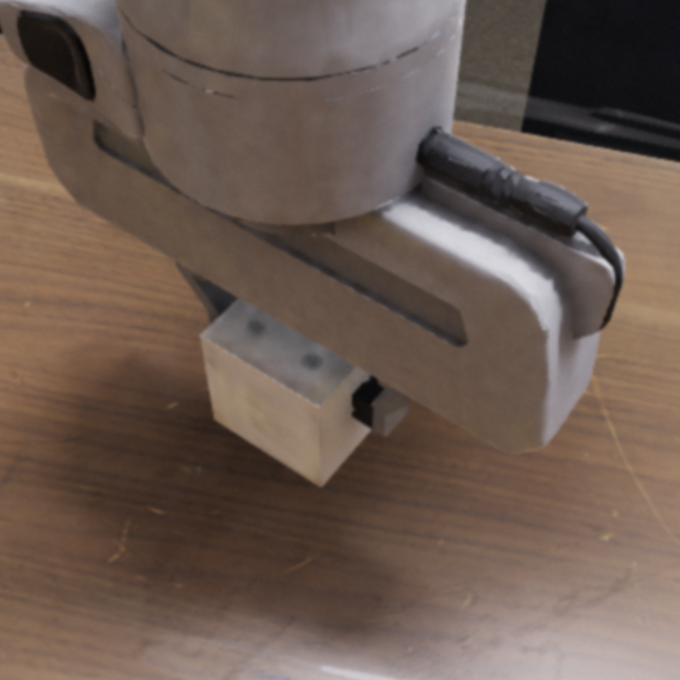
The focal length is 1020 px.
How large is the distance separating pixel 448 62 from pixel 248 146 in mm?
54

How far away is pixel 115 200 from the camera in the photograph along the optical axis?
0.36 metres

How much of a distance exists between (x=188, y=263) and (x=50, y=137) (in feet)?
0.20

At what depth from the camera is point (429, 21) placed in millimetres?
239

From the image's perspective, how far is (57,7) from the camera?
0.28m

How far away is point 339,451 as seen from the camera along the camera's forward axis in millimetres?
381

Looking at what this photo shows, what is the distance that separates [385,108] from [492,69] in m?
1.85

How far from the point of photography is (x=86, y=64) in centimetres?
28.1

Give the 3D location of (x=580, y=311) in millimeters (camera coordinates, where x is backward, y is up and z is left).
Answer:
(-270, 7, -63)

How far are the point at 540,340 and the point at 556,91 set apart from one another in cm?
60.1

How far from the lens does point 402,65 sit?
0.790 ft

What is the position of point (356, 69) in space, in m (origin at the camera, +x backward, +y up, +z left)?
(-0.234, 0.061, -0.004)

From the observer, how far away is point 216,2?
225 mm

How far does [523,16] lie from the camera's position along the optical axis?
2117 millimetres

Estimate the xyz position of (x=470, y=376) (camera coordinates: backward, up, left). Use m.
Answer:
(-0.295, -0.011, -0.038)

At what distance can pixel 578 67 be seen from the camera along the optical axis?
0.80 meters
